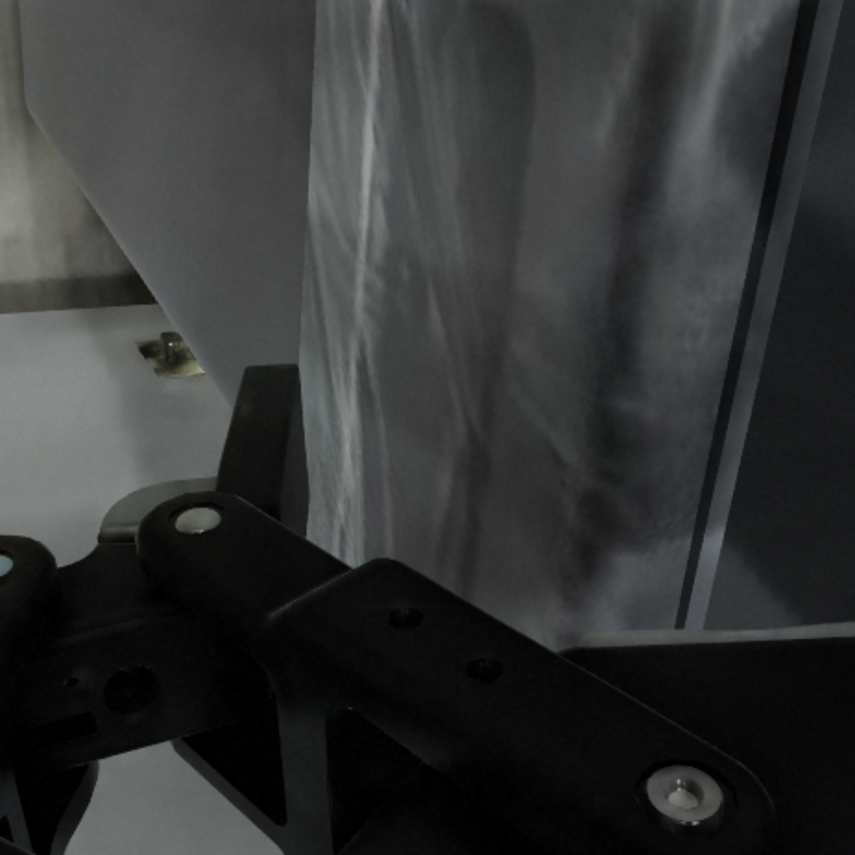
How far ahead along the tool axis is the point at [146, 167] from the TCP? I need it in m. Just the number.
0.294
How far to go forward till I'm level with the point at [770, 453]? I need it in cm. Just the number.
22.6
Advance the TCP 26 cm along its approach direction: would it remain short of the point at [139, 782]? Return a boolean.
False
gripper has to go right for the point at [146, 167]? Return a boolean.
False
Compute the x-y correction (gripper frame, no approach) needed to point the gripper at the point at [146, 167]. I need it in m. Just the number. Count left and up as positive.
0.120, -0.044
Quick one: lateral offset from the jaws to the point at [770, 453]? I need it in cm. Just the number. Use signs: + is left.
-11.0
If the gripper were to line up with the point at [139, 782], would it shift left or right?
left
